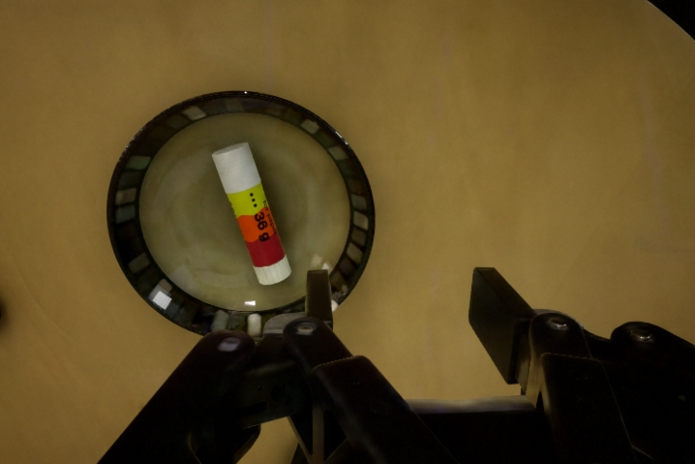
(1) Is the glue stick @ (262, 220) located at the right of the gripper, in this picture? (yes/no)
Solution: No.
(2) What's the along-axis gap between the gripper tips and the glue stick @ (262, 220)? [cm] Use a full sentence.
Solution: Measured along the approach axis, the fingertips are short of the glue stick @ (262, 220) by 21.0 centimetres.
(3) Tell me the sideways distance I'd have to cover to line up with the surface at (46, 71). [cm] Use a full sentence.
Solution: The left-right offset of the surface at (46, 71) with respect to the end effector is 23.1 centimetres left.
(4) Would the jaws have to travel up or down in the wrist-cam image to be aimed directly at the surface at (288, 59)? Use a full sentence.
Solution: To line up on the surface at (288, 59), the camera view shows the gripper should go up.
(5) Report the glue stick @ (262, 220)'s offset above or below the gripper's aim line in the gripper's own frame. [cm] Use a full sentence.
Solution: The TCP, moving up or down in the tool frame to center on the glue stick @ (262, 220), needs to go 4.0 centimetres down.
